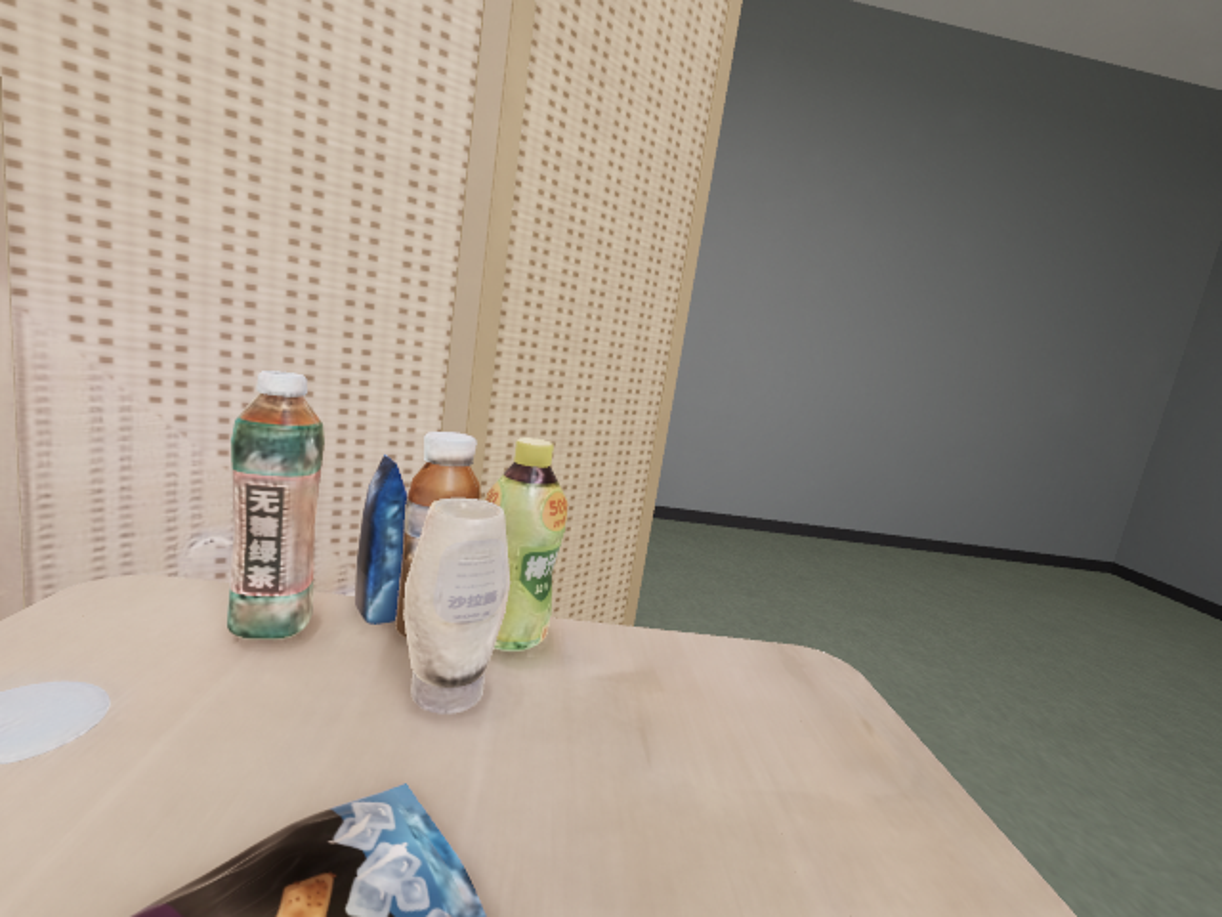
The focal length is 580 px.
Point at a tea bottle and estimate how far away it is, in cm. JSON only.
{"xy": [289, 434], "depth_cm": 42.2}
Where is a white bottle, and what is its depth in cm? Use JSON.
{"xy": [466, 551], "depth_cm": 37.8}
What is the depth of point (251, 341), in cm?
66.1
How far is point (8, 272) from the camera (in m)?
0.544
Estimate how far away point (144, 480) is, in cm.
64.0
